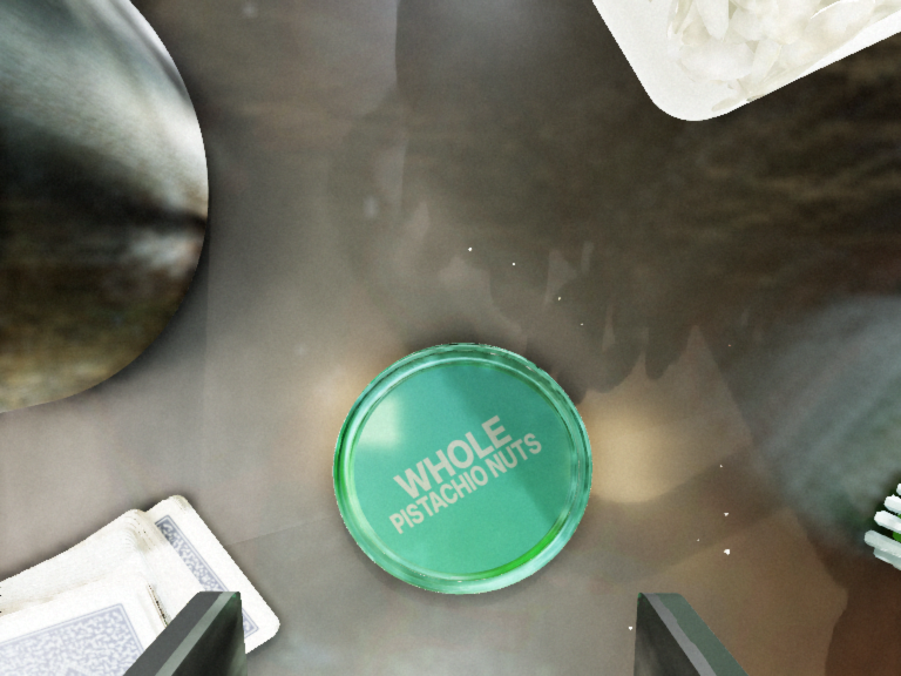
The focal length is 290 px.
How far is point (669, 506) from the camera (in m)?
0.104
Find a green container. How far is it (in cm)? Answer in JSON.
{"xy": [422, 455], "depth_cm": 9.7}
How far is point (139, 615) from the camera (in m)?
0.087
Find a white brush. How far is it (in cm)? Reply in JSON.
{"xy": [889, 551], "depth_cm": 9.7}
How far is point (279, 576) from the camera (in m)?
0.107
